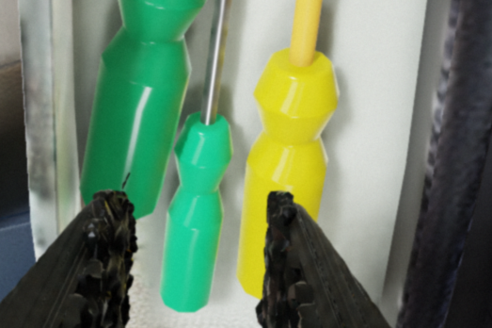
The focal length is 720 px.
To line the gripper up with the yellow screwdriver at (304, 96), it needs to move 2 centimetres to the right.
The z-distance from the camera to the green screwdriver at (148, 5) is 16 centimetres.
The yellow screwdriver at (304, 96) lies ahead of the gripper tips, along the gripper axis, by 7 centimetres.
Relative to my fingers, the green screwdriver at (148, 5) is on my left.
